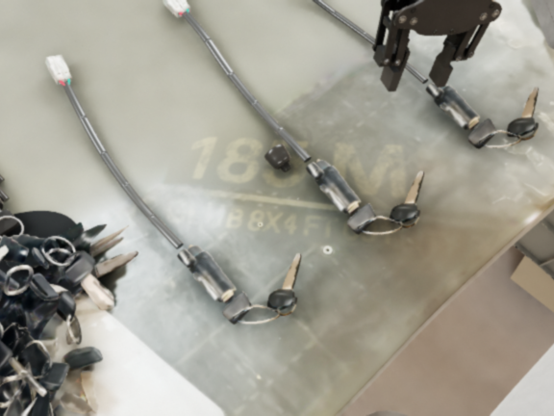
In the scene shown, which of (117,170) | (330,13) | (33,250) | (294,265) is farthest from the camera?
(330,13)

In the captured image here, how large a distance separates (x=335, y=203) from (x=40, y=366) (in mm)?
263

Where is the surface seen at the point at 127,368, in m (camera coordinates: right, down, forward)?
(-0.111, 0.119, 0.705)

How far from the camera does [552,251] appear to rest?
4.927 feet

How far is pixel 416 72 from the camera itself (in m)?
0.84

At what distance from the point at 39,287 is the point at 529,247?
3.381 ft

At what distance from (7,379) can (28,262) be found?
12.2 centimetres

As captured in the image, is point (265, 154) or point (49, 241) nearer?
point (49, 241)

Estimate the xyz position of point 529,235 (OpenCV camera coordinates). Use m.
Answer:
(0.396, 0.043, 1.511)

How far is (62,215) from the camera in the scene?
0.76 meters

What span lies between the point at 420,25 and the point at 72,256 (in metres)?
0.31

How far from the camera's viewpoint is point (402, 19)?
68.1 cm

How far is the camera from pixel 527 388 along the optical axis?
303 millimetres

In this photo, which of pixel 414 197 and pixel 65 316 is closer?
pixel 65 316

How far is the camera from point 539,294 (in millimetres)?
1671

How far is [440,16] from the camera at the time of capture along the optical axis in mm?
695

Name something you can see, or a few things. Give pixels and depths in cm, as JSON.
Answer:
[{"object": "black key switch", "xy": [192, 261], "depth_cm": 72.9}]

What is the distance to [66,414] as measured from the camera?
68.6cm
